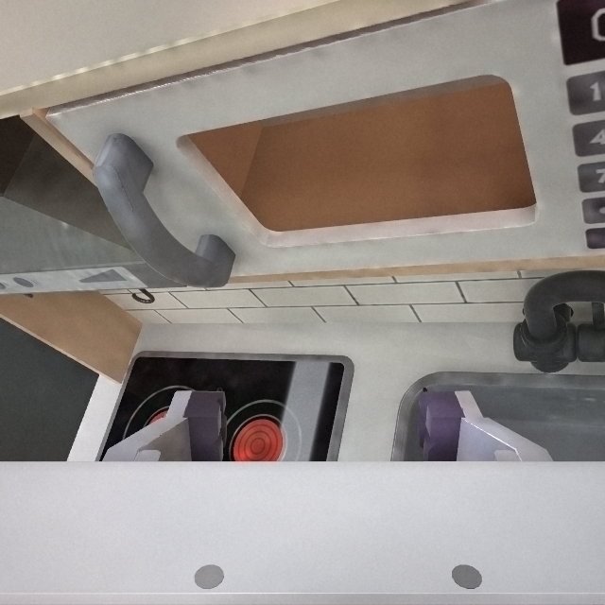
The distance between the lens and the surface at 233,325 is sixty-seven centimetres.
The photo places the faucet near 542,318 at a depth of forty-three centimetres.
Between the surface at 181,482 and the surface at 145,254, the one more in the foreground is the surface at 181,482.
